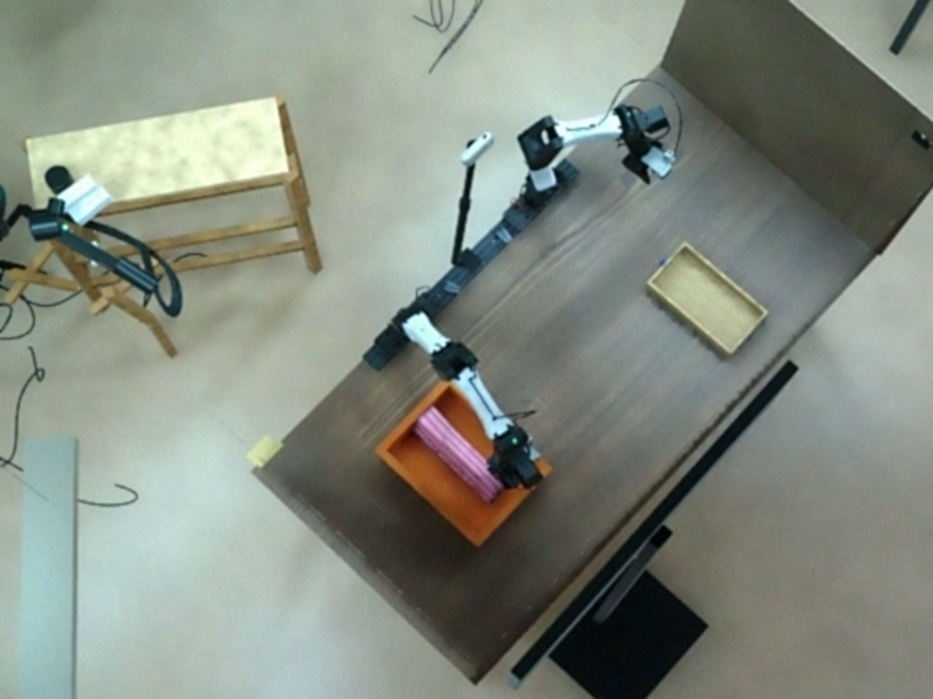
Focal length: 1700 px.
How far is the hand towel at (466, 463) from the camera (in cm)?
447.2
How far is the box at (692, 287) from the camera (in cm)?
466.8
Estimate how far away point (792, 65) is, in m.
4.212
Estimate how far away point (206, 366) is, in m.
5.332
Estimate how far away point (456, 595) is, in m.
4.433
